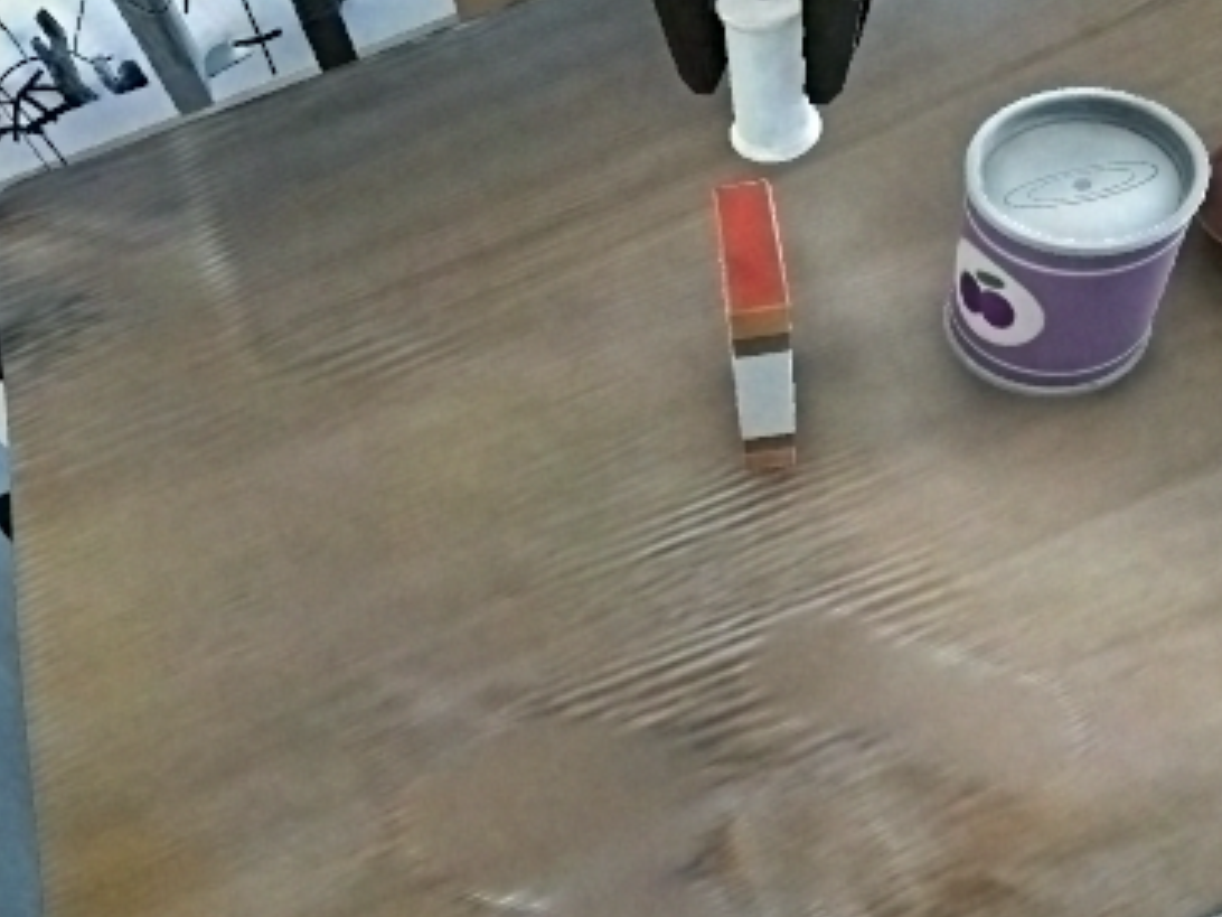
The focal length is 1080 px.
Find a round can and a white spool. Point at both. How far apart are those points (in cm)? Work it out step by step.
Round can: pixel (1075, 199), depth ≈ 30.0 cm
White spool: pixel (767, 105), depth ≈ 33.6 cm
Offset across the image ≈ 9.2 cm
Depth offset = 33.6 - 30.0 = 3.6 cm
Total distance = √(offset across the image² + depth offset²) = √(9.2² + 3.6²) = 9.9 cm
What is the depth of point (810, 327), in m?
0.36
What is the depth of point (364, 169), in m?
0.43
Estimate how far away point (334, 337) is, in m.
0.39
